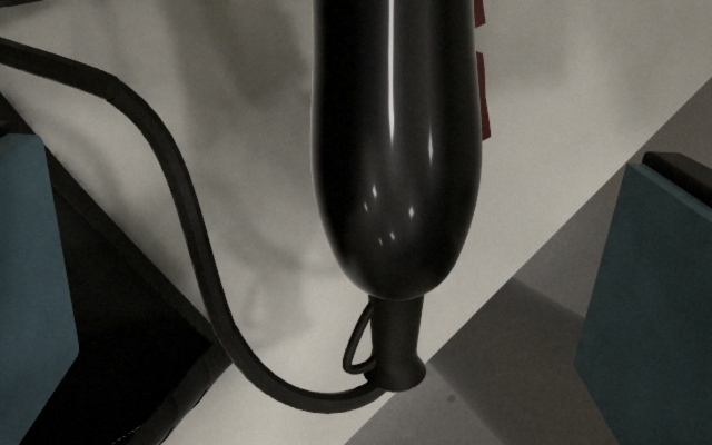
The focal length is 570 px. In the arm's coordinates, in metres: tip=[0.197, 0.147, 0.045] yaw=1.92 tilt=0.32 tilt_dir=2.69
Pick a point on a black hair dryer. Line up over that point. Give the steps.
Black hair dryer: pixel (387, 170)
Spot straight below the gripper: (240, 149)
Error right in the picture ≈ 0.023 m
Error up in the picture ≈ 0.004 m
Picture right, in the arm's axes = (cos(yaw), sin(yaw)) = (cos(1.92), sin(1.92)) = (-0.342, 0.940)
Picture up, in the arm's axes = (-sin(yaw), cos(yaw)) = (-0.940, -0.342)
Move = error right × picture right + error up × picture up = 0.023 × (-0.342, 0.940) + 0.004 × (-0.940, -0.342) = (-0.012, 0.020) m
Target = tip + move = (0.197, 0.147) + (-0.012, 0.020) = (0.185, 0.167) m
Length of the move = √((-0.012)² + 0.020²) = 0.023 m
Lined up to begin with (within 0.02 m)? 0.023 ≥ 0.02, so no
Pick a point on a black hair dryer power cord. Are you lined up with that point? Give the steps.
Black hair dryer power cord: pixel (203, 259)
Spot straight below the gripper: (240, 149)
Error right in the picture ≈ -0.015 m
Error up in the picture ≈ -0.020 m
Picture right, in the arm's axes = (cos(yaw), sin(yaw)) = (cos(1.92), sin(1.92)) = (-0.342, 0.940)
Picture up, in the arm's axes = (-sin(yaw), cos(yaw)) = (-0.940, -0.342)
Move = error right × picture right + error up × picture up = -0.015 × (-0.342, 0.940) + (-0.020) × (-0.940, -0.342) = (0.024, -0.007) m
Target = tip + move = (0.197, 0.147) + (0.024, -0.007) = (0.221, 0.140) m
Length of the move = √(0.024² + (-0.007)²) = 0.025 m
Lined up (within 0.02 m)? 0.025 ≥ 0.02, so no
